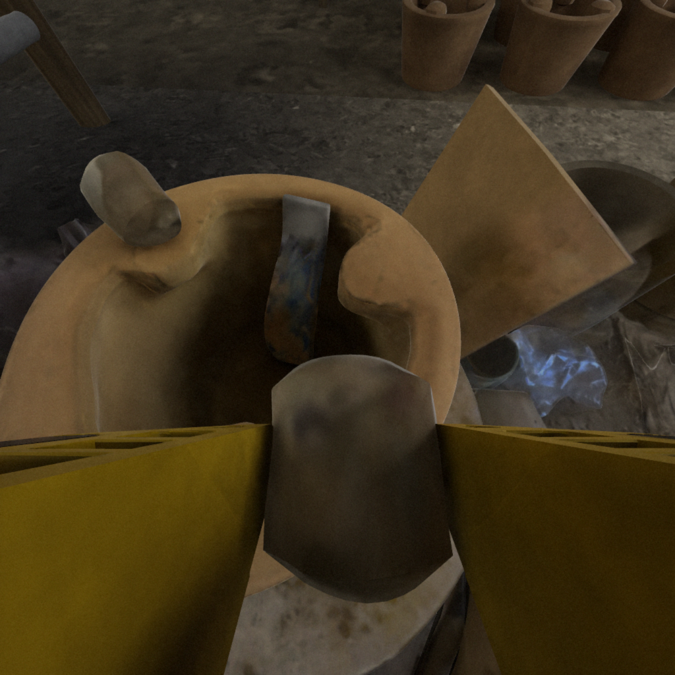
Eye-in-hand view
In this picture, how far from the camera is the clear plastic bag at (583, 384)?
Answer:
451 millimeters
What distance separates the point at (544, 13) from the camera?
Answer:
779 millimeters
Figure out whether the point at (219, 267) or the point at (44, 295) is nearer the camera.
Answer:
the point at (44, 295)
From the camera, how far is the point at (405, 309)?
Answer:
181 millimeters
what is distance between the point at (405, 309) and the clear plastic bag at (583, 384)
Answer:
458 millimeters
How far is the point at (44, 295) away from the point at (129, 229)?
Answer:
75 millimeters
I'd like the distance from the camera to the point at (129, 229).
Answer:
169 millimeters
